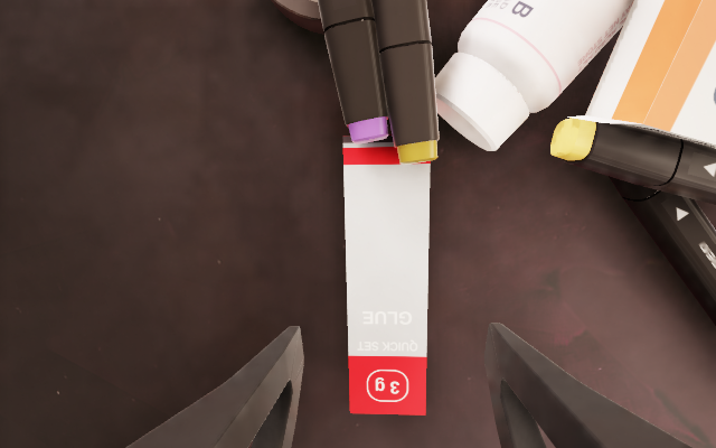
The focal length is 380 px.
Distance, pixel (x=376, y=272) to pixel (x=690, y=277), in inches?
4 inches
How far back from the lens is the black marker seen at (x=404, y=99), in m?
0.10 metres
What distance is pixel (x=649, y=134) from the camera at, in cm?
10 centimetres
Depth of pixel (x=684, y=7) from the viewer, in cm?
9 centimetres
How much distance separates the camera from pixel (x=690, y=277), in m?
0.13 metres
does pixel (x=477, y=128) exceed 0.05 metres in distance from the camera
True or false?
true
